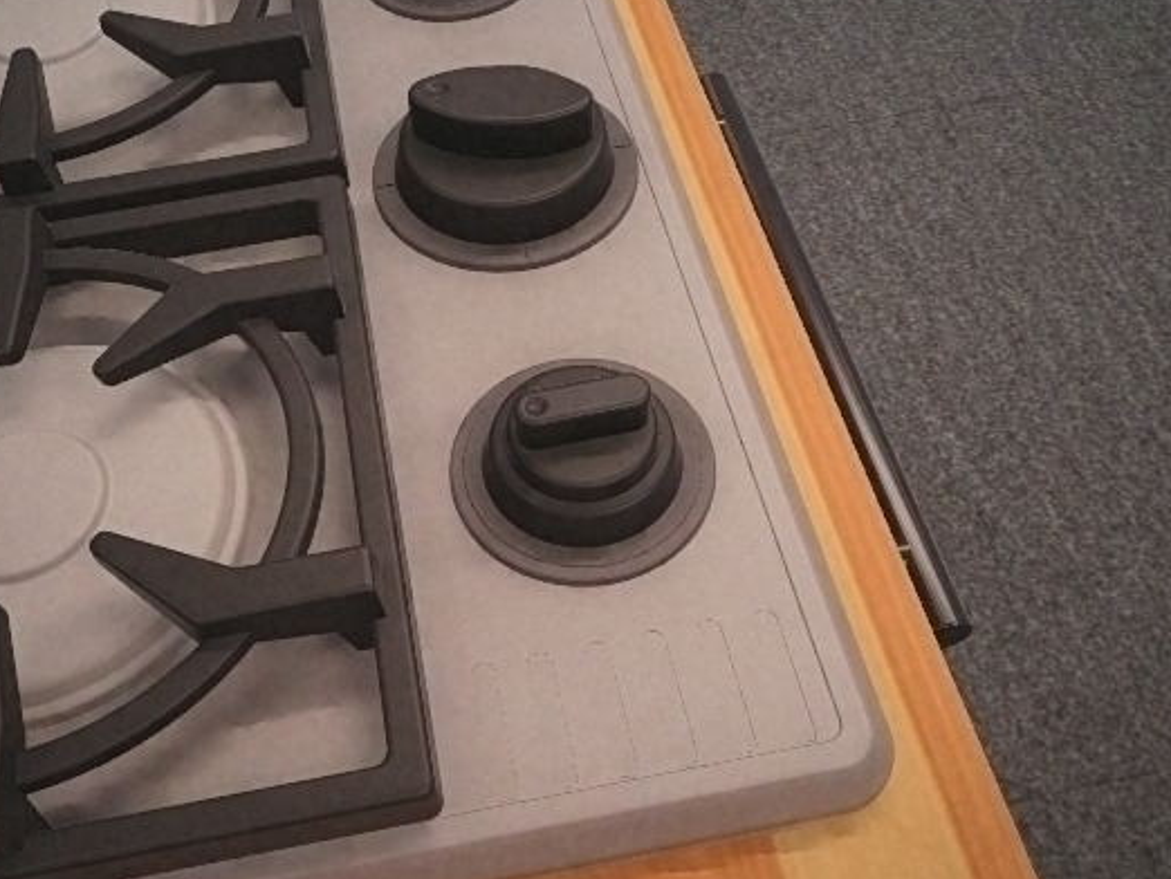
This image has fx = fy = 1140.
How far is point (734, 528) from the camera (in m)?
0.20
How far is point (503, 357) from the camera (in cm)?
22.3
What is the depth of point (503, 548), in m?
0.20
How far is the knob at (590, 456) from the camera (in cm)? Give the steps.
Actual size: about 3.5 cm
Edges: (482, 456), (684, 456)
Size in pixels = 684 - 482 = 202 px
Depth = focal length * actual size / size in pixels = 1140 * 3.5 / 202 = 19.8 cm
